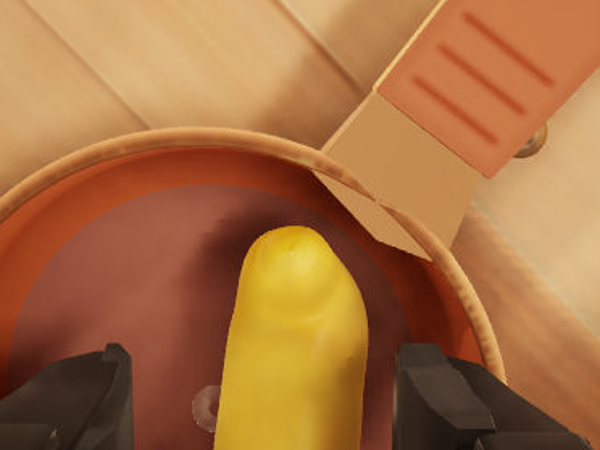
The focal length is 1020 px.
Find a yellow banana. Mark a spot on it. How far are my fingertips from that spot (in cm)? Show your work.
Where the fingertips would meet: at (266, 424), depth ≈ 15.2 cm
Yellow banana: at (279, 436), depth ≈ 15.1 cm
Ahead = object depth - fingertip depth = 15.1 - 15.2 = -0.1 cm
Right of the fingertips ≈ 0.2 cm
Down from the fingertips ≈ 0.1 cm
Distance = sqrt(ahead^2 + right^2 + down^2) = sqrt((-0.1)^2 + 0.2^2 + 0.1^2) = 0.2 cm
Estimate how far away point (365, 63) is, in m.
0.166
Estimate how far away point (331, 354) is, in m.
0.150
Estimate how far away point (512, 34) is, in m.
0.138
